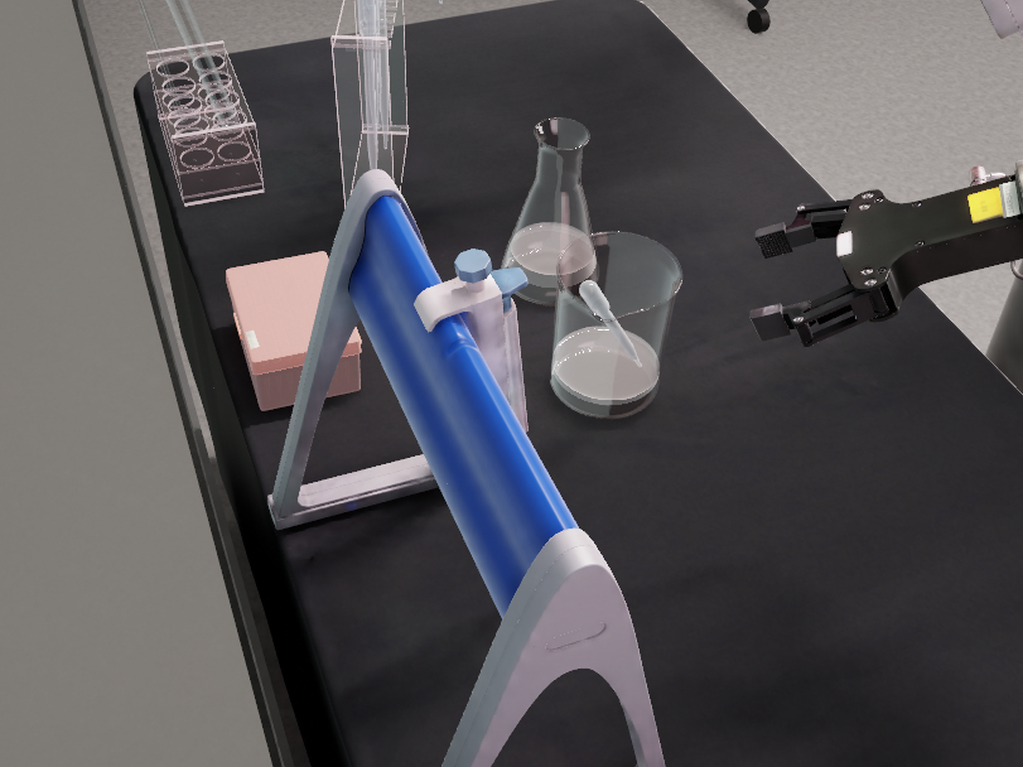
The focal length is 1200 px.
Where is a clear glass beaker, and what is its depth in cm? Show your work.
Location: (601, 386)
Edge pixels: (609, 418), (621, 231)
Size in the image = √((621 − 609)² + (418 − 231)²) = 187 px
True size ≈ 14.4 cm
Distance from the camera = focal length × true size / size in the image = 1200 × 14.4 / 187 = 92.4 cm
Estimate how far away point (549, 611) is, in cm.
50.9
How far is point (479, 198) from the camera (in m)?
1.14
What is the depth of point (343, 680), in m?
0.77
